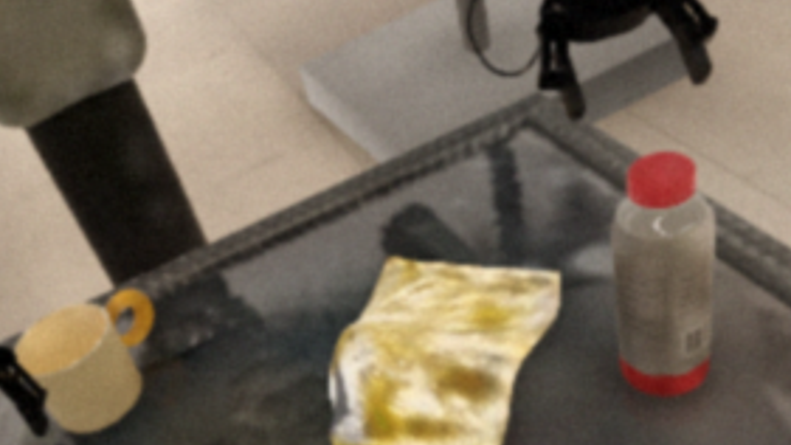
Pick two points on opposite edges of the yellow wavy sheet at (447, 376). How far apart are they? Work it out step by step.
True span ≈ 14.8 cm
Edge pixels: (332, 364), (511, 383)
Span in the image = √((511 - 332)² + (383 - 364)²) = 180 px
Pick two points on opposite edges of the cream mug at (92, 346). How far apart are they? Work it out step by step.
True span ≈ 11.2 cm
Edge pixels: (67, 305), (131, 407)
Span in the image = √((131 - 67)² + (407 - 305)²) = 120 px
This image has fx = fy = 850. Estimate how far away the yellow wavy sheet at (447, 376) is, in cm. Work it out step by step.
Depth = focal length · true span / span in the image = 850 · 14.8 / 180 = 69.9 cm
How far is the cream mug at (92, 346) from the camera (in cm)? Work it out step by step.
Depth = focal length · true span / span in the image = 850 · 11.2 / 120 = 79.3 cm
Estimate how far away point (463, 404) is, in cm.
64.7
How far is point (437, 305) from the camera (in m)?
0.732
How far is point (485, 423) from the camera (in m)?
0.627
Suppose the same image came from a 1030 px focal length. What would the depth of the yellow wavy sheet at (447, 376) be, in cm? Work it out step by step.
Depth = focal length · true span / span in the image = 1030 · 14.8 / 180 = 84.7 cm
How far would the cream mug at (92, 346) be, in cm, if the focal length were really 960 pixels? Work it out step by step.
Depth = focal length · true span / span in the image = 960 · 11.2 / 120 = 89.6 cm
